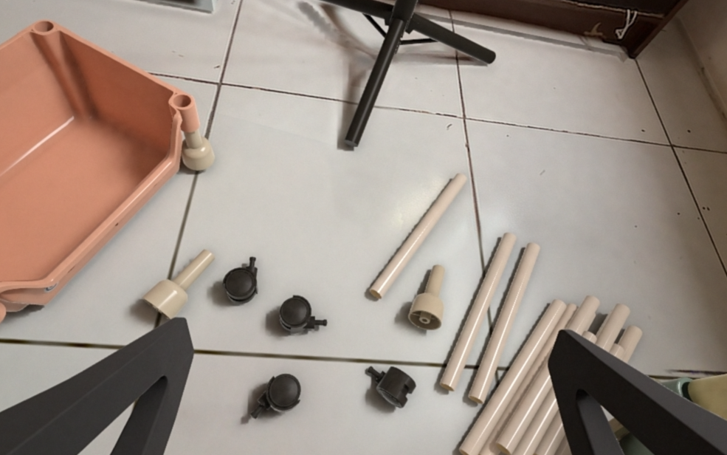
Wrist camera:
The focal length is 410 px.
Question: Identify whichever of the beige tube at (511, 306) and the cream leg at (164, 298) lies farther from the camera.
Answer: beige tube

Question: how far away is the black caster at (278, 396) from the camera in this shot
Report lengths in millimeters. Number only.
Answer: 424

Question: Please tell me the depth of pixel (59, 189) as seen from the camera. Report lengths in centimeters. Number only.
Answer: 51.8

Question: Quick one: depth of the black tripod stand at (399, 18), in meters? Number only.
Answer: 0.628

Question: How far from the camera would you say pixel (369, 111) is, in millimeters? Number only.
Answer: 617

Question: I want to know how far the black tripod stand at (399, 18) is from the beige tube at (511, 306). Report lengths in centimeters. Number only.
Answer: 45.8

